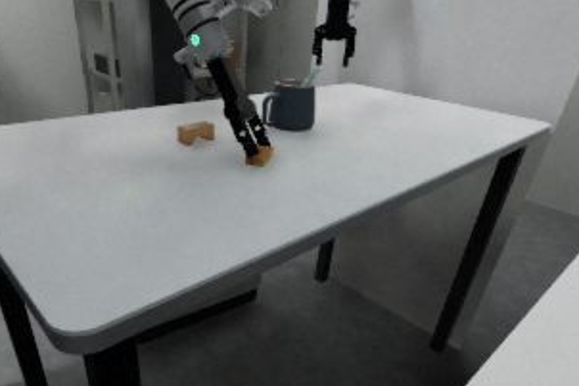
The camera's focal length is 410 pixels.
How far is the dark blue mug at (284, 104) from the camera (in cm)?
80.5
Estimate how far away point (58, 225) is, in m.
0.432
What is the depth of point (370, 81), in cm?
131.2
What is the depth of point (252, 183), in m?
0.562
